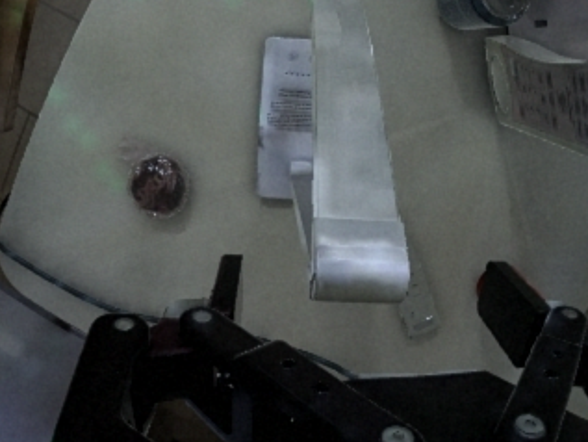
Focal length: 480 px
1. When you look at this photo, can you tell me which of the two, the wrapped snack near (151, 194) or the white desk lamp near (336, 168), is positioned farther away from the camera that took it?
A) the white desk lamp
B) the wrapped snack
B
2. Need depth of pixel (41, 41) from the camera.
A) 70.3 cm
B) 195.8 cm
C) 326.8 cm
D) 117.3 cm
D
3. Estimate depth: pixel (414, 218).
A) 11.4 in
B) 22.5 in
B
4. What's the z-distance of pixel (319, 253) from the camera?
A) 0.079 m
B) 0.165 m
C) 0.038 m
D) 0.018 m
B
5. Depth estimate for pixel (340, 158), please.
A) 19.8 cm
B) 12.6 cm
A
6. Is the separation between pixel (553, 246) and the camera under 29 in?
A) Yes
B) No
A
